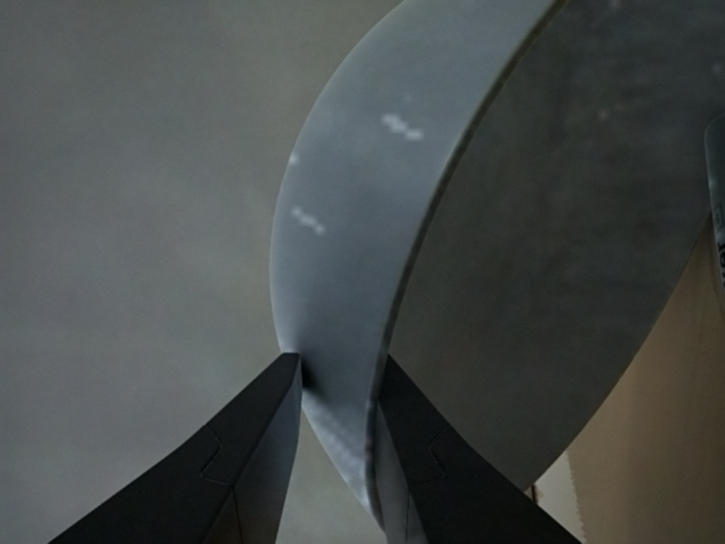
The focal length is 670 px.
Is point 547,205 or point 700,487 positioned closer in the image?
point 700,487

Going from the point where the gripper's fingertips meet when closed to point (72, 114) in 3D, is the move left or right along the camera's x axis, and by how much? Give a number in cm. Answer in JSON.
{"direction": "left", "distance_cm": 29.1}

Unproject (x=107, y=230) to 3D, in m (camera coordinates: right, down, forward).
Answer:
(-0.269, -0.043, 0.705)

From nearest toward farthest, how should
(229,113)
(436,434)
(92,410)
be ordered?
(436,434)
(229,113)
(92,410)

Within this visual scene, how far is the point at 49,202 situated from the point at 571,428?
631 millimetres

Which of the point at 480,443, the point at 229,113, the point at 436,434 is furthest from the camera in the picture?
the point at 229,113

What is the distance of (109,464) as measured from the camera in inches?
30.15

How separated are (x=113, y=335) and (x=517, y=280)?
57.9cm

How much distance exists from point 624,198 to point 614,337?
0.05m

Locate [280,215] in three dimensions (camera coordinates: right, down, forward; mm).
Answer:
(-19, -13, 154)

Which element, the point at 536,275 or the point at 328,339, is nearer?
the point at 328,339

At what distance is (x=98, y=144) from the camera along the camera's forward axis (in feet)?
2.25

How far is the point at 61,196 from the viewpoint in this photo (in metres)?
0.70

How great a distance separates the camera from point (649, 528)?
10.74 inches

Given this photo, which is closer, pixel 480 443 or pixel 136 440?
pixel 480 443

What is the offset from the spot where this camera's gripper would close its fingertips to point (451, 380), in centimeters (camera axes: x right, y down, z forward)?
(3.8, 1.9, 9.6)

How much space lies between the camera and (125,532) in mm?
85

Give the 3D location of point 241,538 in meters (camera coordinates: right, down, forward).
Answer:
(-0.018, 0.041, 0.102)

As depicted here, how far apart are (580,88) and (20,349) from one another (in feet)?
2.31

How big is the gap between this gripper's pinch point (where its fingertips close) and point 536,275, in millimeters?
134

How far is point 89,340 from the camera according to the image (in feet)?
2.41

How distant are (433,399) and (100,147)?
56.4 cm

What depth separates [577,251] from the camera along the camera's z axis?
256 mm

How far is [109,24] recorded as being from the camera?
0.66 metres

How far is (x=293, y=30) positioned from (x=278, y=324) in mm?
543

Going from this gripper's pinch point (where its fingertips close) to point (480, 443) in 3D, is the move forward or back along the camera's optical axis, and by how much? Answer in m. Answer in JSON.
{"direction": "forward", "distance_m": 0.081}

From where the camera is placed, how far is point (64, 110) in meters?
0.68
